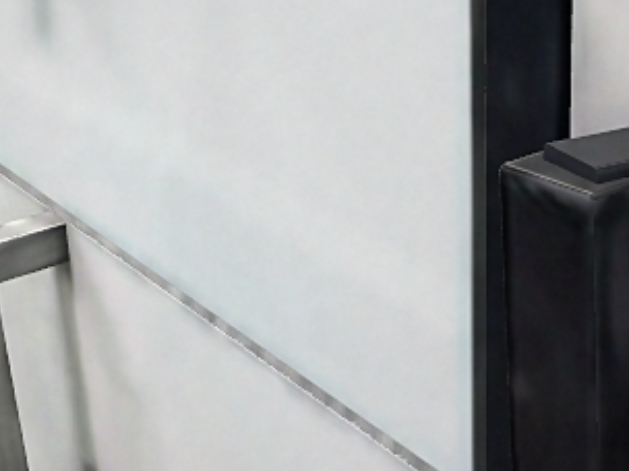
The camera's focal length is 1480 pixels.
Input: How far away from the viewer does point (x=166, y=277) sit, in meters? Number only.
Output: 0.340
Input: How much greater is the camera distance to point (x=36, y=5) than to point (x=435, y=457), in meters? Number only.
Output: 0.104
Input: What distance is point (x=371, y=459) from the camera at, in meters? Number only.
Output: 0.284
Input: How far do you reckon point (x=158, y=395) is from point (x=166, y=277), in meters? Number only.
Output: 0.039
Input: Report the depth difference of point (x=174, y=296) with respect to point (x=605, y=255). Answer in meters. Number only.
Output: 0.171
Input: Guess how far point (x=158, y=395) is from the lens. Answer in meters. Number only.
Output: 0.364
